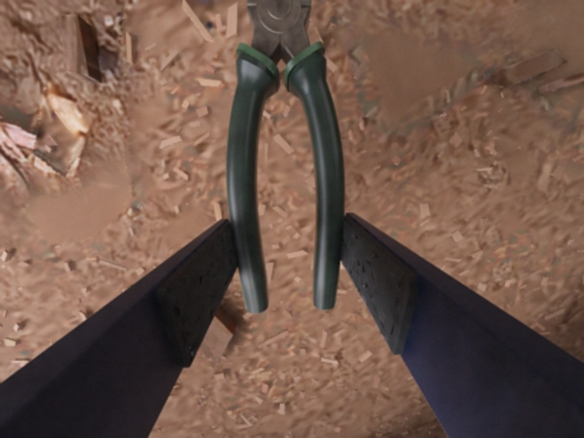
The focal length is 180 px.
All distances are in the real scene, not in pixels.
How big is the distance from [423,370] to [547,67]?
25.4cm

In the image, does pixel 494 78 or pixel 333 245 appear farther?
pixel 494 78

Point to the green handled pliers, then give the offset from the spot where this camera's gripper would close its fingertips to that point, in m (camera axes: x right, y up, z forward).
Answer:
[305,59], offset (0.007, 0.072, -0.024)

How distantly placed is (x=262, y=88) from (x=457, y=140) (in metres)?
0.175

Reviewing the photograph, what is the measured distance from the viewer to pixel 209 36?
0.140m

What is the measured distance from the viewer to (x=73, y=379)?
24mm

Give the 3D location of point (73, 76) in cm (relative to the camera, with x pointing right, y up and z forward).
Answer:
(-17.1, 11.2, 13.9)

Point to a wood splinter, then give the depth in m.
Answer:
(578, 77), 0.145 m

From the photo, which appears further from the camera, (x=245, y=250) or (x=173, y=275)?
(x=245, y=250)

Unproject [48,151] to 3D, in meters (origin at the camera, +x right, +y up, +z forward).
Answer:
(-0.204, 0.057, 0.148)

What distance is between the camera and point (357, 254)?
0.230 ft

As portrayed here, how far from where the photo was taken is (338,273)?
0.088 meters

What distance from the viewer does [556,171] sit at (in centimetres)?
15.9

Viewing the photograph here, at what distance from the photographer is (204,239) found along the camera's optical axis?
6.3 cm

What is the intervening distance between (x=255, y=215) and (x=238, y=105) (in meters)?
0.046

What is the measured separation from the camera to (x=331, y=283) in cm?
8.7

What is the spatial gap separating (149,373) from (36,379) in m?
0.018

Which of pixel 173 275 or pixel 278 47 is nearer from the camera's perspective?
pixel 173 275

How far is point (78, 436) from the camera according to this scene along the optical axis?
24 millimetres
